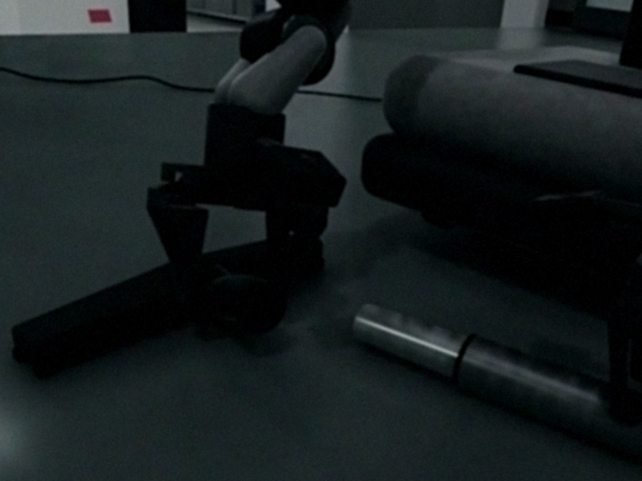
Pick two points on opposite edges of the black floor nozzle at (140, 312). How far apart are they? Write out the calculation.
True size ≈ 17.6 cm
Opposite edges: (13, 340), (274, 284)
Apparent size = √((274 - 13)² + (340 - 284)²) = 267 px
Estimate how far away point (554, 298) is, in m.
0.639
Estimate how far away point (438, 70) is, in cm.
62.3
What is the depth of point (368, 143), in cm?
68.0
